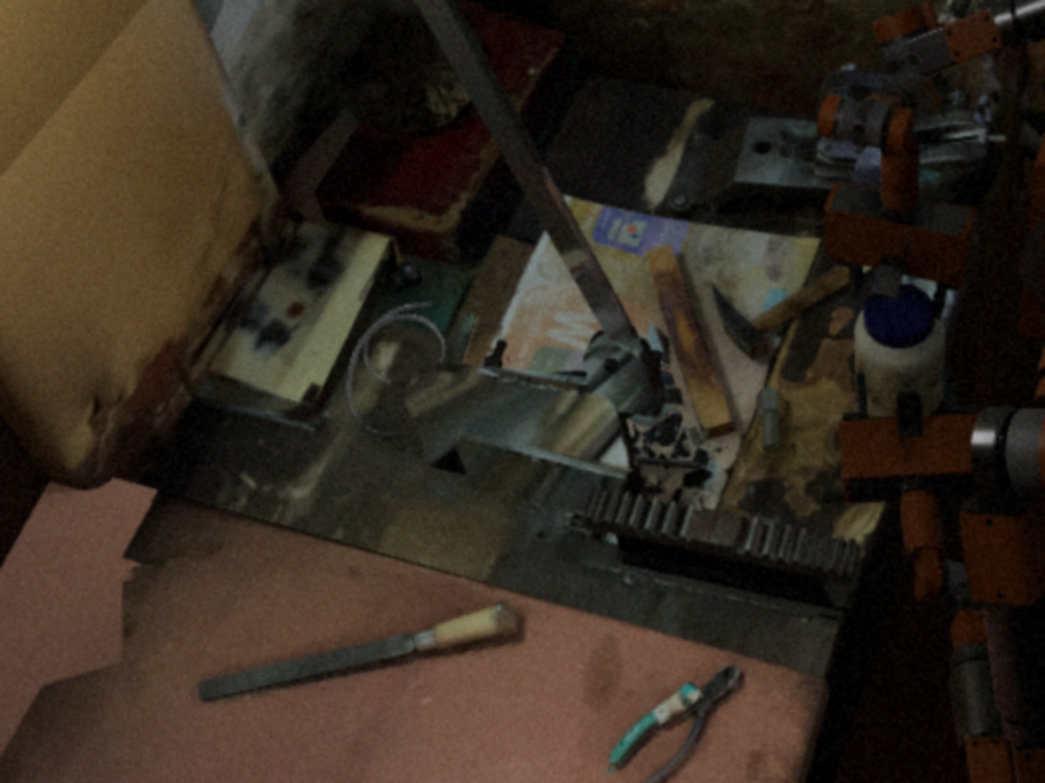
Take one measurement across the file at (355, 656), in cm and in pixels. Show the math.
Actual size: about 39.9 cm
Opposite edges: (200, 698), (516, 614)
Size in the image = sqrt((516 - 200)^2 + (698 - 614)^2) = 327 px
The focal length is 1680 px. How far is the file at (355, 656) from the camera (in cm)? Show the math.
Distance from the camera = focal length * actual size / size in the image = 1680 * 39.9 / 327 = 205.0 cm
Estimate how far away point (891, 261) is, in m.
1.882
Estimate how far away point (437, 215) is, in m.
2.374
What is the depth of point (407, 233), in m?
2.422
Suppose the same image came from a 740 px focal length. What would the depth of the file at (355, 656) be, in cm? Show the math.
Distance from the camera = focal length * actual size / size in the image = 740 * 39.9 / 327 = 90.3 cm
